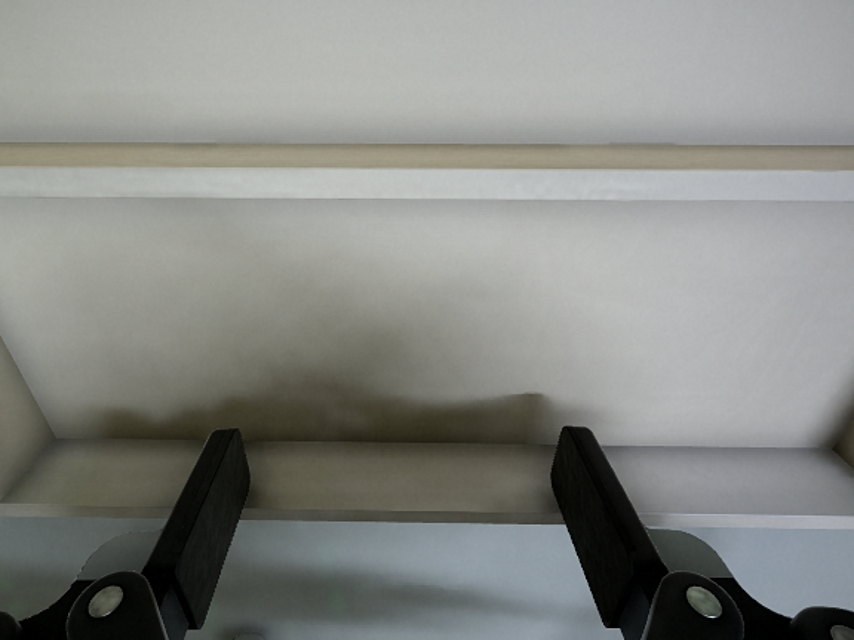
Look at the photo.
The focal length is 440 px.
Question: If you want to line up with the point at [246, 541], is it a left or a right move?
Options: right | left
Answer: left

Question: In this wrist-cam shot, is the point at [220, 615] on the left or the right side of the fingers?
Options: left | right
Answer: left

Question: Specify the displacement of the fingertips to the point at [842, 532], resolved along the gripper's left-right, up-down and forward-back axes.
Options: left: 161 mm, up: 58 mm, forward: 5 mm | left: 161 mm, down: 58 mm, forward: 5 mm | right: 161 mm, up: 58 mm, forward: 5 mm | right: 161 mm, down: 58 mm, forward: 5 mm
Answer: right: 161 mm, down: 58 mm, forward: 5 mm

Question: Robot, how far forward along the approach axis is the point at [246, 541] from your fingertips?
Answer: 9 mm

Question: How far forward of the tool tip is the point at [220, 615], along the tool axis?
Answer: 10 mm

